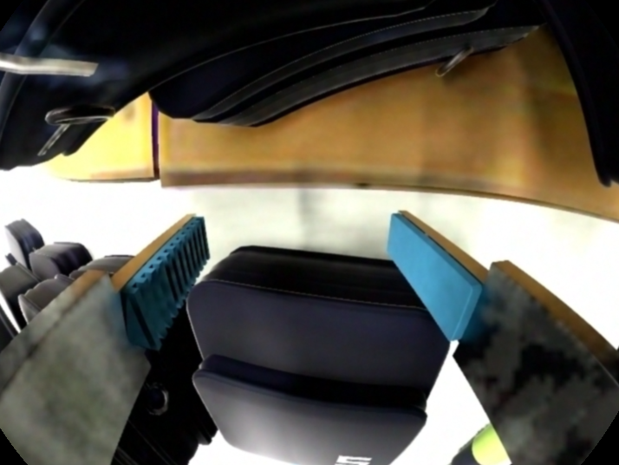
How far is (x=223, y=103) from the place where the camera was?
70mm

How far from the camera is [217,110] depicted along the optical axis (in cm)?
7.2

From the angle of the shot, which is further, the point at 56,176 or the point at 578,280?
the point at 56,176

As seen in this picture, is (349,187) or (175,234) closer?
(175,234)

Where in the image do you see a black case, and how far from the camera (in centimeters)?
[341,319], 10.0 centimeters

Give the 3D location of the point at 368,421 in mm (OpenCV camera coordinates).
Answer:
(30, 93, 97)

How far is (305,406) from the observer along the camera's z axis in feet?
0.33

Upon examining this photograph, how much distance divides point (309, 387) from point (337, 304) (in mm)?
50

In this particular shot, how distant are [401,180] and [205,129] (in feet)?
0.38

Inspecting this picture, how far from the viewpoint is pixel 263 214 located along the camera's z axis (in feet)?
0.49

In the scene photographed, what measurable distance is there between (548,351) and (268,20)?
0.275 feet

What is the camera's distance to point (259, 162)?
13.4 centimetres

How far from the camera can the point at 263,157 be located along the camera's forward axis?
133 mm

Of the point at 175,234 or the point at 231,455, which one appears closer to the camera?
the point at 175,234

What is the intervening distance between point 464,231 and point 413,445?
28.5 cm

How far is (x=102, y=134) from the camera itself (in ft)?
0.48

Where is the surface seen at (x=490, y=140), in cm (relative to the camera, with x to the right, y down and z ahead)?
(10.0, -5.0, 10.6)

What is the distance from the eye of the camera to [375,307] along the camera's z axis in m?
0.10
